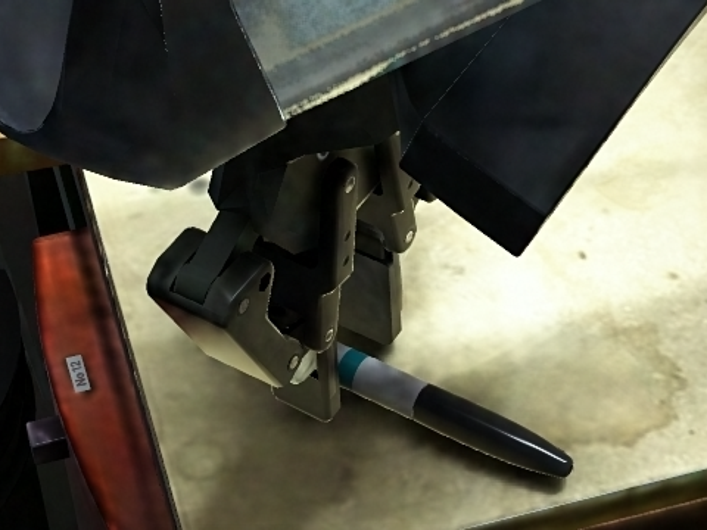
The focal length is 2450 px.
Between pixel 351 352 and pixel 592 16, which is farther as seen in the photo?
pixel 351 352

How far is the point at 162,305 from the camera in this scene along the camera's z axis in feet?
2.163

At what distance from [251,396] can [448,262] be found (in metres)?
0.082

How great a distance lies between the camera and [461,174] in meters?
0.564

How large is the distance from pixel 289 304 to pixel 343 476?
6.4 centimetres

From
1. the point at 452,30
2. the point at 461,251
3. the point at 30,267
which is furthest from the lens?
the point at 30,267

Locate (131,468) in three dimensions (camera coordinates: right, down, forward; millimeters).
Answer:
(-71, 65, 779)

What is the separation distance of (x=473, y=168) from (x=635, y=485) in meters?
0.195

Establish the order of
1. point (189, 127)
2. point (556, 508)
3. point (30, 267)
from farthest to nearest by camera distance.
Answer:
point (30, 267), point (556, 508), point (189, 127)

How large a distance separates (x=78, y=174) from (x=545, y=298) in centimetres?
17.7

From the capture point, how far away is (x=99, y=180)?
81.8 centimetres

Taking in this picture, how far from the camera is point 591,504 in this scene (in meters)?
0.726

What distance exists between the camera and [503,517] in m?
0.719

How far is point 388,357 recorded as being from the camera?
76.2 cm

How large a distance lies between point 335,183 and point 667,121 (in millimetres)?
199

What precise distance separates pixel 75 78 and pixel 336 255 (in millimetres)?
252

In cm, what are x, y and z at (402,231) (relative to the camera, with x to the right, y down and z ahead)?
(1.5, -1.0, 72.4)

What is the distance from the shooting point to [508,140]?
0.565 meters

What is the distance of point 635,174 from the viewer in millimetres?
810

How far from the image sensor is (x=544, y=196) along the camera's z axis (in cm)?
56.0

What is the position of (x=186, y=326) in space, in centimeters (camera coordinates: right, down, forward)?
(-4.6, 1.7, 67.1)

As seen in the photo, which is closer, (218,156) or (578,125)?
(218,156)
